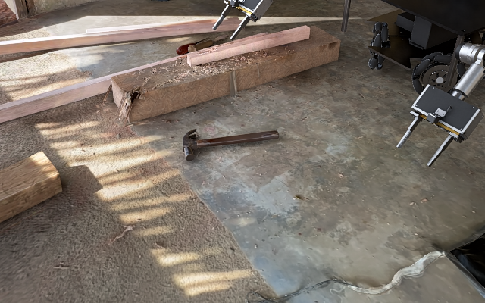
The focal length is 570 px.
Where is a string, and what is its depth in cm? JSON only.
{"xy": [433, 255], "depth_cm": 139.8}
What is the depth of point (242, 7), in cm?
190.8
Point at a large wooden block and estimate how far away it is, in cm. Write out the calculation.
Pixel: (166, 86)
Edge pixels: (113, 101), (231, 70)
Size in the image = √((231 - 113)² + (101 - 70)²) = 122 px
Actual size ≈ 40.7 cm
Distance from the camera = focal length · actual size / size in the image = 570 · 40.7 / 122 = 190.2 cm
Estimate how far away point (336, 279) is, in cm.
133.7
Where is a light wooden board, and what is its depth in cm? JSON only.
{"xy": [102, 37], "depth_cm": 225.7}
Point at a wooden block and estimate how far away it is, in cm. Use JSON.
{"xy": [22, 182], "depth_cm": 152.7}
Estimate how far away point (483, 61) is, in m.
1.47
